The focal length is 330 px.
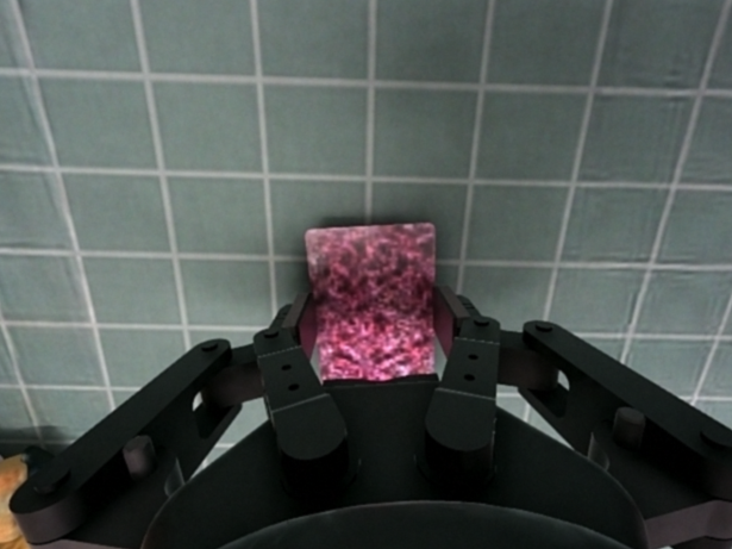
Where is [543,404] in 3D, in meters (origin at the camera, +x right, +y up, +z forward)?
(0.054, -0.040, 0.102)

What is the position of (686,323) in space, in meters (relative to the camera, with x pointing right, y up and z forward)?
(0.169, -0.026, 0.174)

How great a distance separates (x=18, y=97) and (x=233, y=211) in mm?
98

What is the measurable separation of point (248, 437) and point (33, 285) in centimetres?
17.4

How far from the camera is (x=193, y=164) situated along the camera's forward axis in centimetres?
15.1

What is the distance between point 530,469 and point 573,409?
0.04 m

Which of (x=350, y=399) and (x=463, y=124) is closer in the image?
(x=350, y=399)

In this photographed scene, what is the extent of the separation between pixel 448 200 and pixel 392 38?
71 mm

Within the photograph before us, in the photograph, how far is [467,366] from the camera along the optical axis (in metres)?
0.08

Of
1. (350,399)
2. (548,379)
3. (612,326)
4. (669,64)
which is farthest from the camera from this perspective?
(612,326)

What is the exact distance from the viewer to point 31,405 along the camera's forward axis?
19.2 centimetres

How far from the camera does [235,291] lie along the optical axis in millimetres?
170

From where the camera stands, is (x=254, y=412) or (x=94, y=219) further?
(x=254, y=412)

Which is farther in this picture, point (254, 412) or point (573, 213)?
point (254, 412)

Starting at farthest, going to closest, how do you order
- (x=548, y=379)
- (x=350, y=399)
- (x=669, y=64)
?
(x=669, y=64) > (x=548, y=379) > (x=350, y=399)

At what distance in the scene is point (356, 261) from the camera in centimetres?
15.0

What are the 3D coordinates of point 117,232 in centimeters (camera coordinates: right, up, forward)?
(-11.9, 2.0, 16.1)

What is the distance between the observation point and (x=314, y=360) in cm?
18.2

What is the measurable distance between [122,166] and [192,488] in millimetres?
148

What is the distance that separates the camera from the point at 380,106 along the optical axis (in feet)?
0.47

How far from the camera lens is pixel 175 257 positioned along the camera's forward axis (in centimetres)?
16.5

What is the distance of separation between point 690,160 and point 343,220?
16.0cm

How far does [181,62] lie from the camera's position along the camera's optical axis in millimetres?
139
